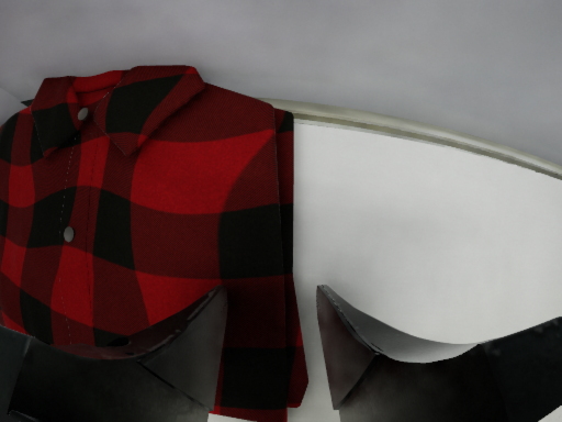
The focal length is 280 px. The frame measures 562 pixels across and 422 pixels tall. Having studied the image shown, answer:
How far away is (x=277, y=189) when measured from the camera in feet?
0.50

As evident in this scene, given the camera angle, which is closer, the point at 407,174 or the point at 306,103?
the point at 407,174

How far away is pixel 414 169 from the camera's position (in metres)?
0.17

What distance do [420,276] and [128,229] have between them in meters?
0.18

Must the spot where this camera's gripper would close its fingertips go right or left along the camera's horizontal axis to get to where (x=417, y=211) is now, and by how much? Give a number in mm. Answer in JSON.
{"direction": "right", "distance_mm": 90}

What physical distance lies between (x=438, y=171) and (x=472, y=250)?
57 mm

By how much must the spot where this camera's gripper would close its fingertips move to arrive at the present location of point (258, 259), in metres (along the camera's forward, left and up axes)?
(0.014, 0.007, 0.009)

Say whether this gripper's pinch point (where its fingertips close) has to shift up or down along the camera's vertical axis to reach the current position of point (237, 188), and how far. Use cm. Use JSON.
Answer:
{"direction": "up", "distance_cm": 4.6}

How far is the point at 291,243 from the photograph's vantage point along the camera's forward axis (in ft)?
0.52

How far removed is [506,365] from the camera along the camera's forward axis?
0.86 inches

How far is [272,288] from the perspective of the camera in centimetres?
14.6

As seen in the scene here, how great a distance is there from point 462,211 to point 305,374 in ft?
0.47

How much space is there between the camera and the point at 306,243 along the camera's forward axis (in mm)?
163

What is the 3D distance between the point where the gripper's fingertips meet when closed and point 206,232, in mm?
44

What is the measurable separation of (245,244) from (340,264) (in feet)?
0.19

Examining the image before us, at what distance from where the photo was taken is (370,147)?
0.17 meters

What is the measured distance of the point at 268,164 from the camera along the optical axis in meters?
0.15

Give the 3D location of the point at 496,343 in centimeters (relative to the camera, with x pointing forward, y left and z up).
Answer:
(2.4, -2.6, -1.6)

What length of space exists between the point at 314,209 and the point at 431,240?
0.08 m

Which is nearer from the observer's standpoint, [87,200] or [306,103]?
[87,200]

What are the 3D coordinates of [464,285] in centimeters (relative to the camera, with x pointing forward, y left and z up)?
(15.4, -12.1, -4.9)

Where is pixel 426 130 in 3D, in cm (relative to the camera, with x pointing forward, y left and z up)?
(18.8, -11.0, 6.1)

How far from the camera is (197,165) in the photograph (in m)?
0.15

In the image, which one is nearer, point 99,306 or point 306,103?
point 99,306

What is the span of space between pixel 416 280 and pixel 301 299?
0.237 ft
